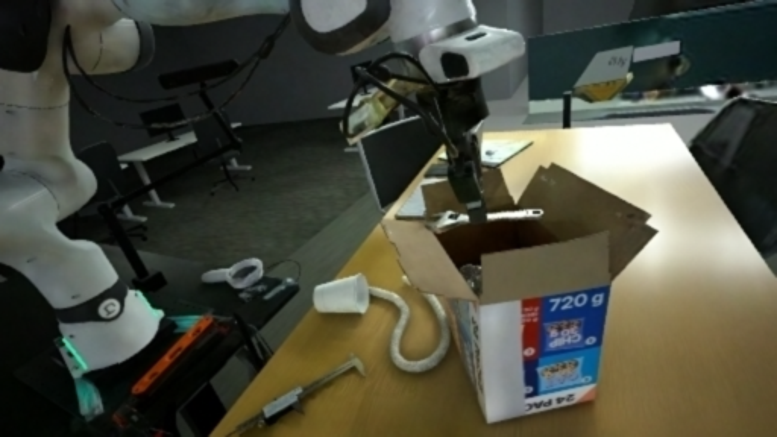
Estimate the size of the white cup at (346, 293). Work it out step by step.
Actual size ≈ 12.7 cm
Endpoints: (314, 293), (368, 293)
Apparent size = 368 - 314 = 54 px
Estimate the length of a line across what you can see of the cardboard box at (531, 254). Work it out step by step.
Actual size ≈ 38.6 cm
Endpoints: (492, 169), (595, 392)
Apparent size = √((595 - 492)² + (392 - 169)²) = 246 px
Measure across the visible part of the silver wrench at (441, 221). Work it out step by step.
Actual size ≈ 5.3 cm
Endpoints: (425, 227), (462, 215)
Apparent size = √((462 - 425)² + (227 - 215)²) = 39 px
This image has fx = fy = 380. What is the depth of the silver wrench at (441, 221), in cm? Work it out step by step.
Distance from the camera = focal length × actual size / apparent size = 380 × 5.3 / 39 = 51.6 cm
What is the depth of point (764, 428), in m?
0.490
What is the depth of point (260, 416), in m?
0.631
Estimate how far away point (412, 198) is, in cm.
132.9
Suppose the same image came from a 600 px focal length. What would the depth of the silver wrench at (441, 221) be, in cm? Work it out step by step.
Distance from the camera = focal length × actual size / apparent size = 600 × 5.3 / 39 = 81.5 cm
